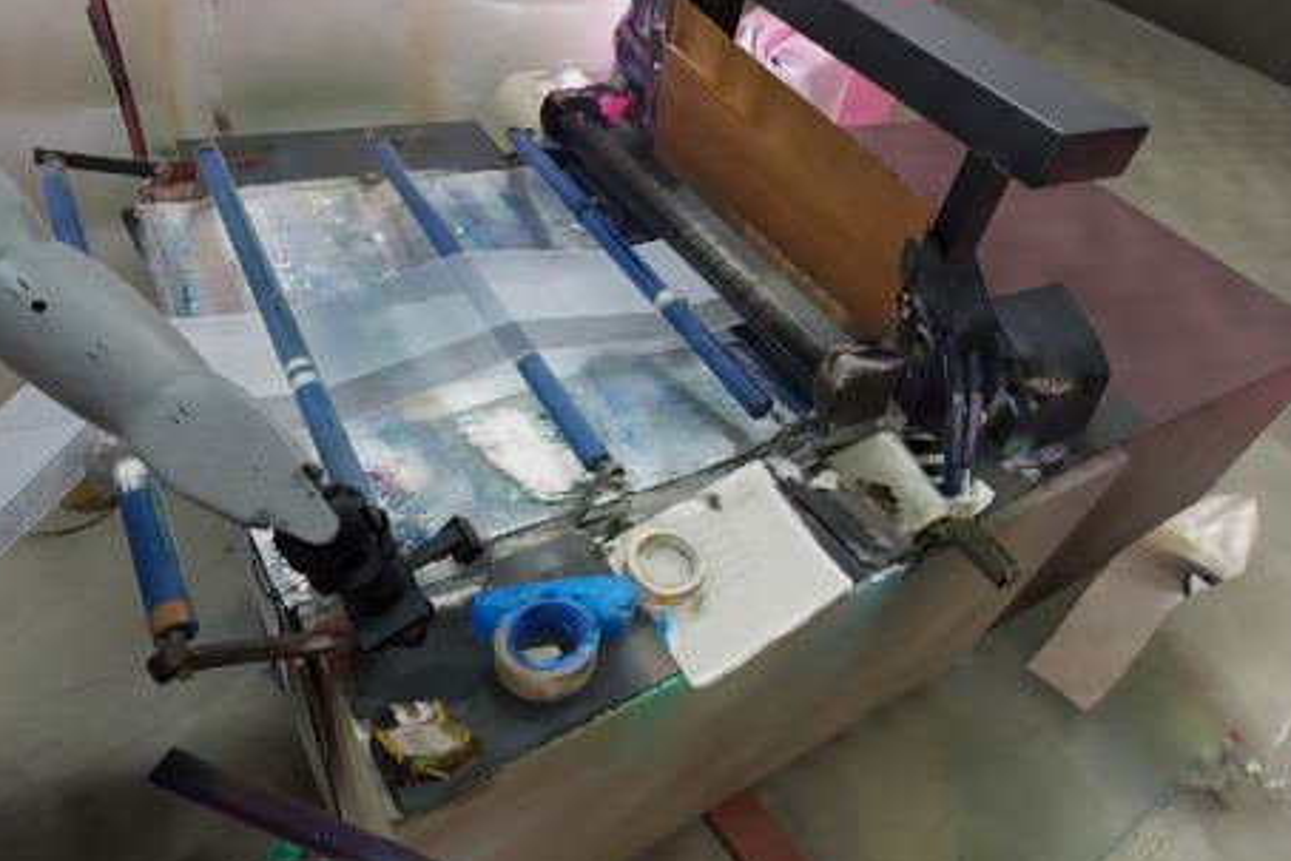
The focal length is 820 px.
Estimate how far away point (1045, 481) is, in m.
1.30
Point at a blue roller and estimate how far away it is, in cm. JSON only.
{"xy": [282, 333], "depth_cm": 104.2}
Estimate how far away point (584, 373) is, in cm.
124.6
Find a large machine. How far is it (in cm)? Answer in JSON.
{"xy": [1013, 231], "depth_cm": 210.1}
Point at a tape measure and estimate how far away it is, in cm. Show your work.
Location: (396, 737)
Opposite edges: (370, 749), (477, 734)
Span in the image = √((477 - 370)² + (749 - 734)²) = 108 px
Real span ≈ 9.9 cm
Distance = focal length × real span / span in the image = 820 × 9.9 / 108 = 75.2 cm
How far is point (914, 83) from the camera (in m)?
1.13
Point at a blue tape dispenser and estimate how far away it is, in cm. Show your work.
Location: (544, 606)
Opposite edges: (548, 583), (563, 695)
Span in the image = √((563 - 548)² + (695 - 583)²) = 113 px
Real span ≈ 11.7 cm
Distance = focal length × real span / span in the image = 820 × 11.7 / 113 = 84.9 cm
